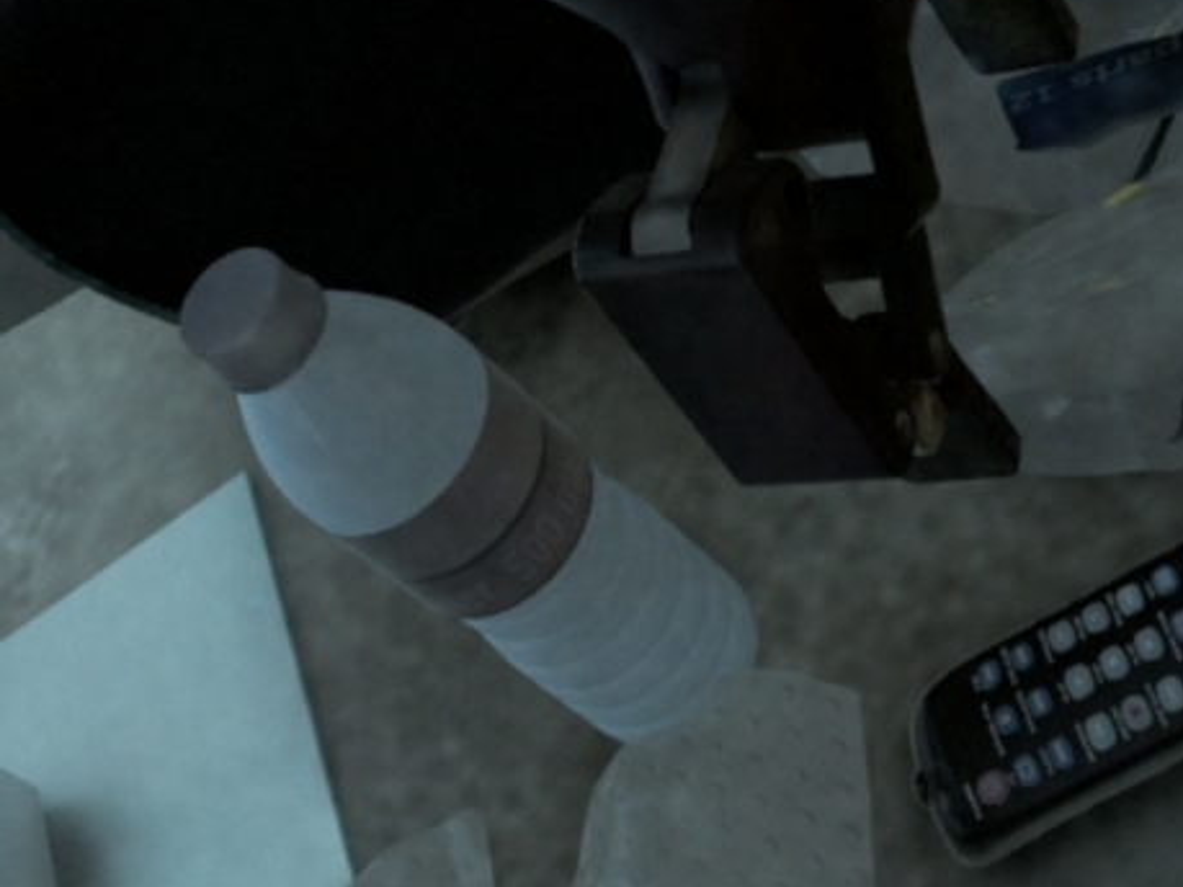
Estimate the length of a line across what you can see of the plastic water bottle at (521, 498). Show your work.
True span ~ 5.4 cm
Opposite edges: (430, 607), (575, 436)
Apparent span = sqrt((575 - 430)**2 + (607 - 436)**2) = 224 px
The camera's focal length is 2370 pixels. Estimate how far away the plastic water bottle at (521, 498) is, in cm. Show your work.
Distance from the camera = focal length * true span / apparent span = 2370 * 5.4 / 224 = 57.1 cm
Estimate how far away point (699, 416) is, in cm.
34.5
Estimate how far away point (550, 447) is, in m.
0.561
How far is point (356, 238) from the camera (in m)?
0.678
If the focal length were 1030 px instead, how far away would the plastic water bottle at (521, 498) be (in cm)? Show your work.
Distance from the camera = focal length * true span / apparent span = 1030 * 5.4 / 224 = 24.8 cm
